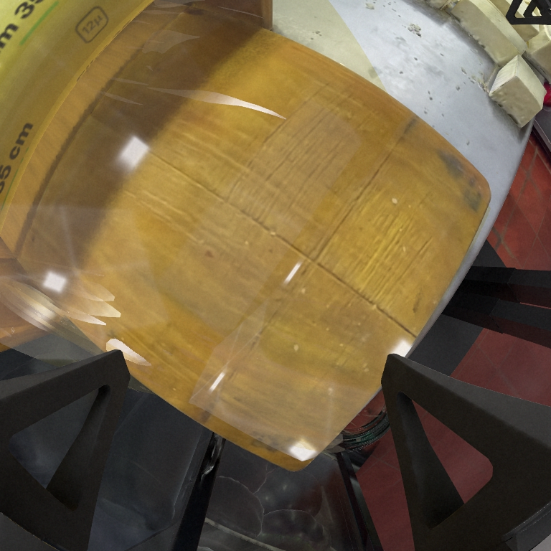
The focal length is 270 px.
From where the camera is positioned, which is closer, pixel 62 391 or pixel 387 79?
pixel 62 391

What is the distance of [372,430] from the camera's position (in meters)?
1.091

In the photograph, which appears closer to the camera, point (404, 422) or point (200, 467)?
point (404, 422)

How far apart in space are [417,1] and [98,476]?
0.581 m

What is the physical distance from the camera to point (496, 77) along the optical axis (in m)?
0.221

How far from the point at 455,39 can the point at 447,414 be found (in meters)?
0.467

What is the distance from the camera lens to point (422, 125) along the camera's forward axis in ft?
0.672

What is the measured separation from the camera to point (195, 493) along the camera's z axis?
0.378m

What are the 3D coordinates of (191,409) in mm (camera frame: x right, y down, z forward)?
(-76, 122, 219)

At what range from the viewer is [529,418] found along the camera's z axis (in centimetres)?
3.1

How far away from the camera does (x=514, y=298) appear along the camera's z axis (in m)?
0.497

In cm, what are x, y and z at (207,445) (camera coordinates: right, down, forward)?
(-15.8, 39.6, 53.5)

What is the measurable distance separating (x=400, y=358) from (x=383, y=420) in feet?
4.232

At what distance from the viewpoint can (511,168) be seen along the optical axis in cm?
23.5

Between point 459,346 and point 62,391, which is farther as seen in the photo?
point 459,346

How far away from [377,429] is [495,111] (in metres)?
1.315

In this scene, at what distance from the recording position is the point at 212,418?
219 mm
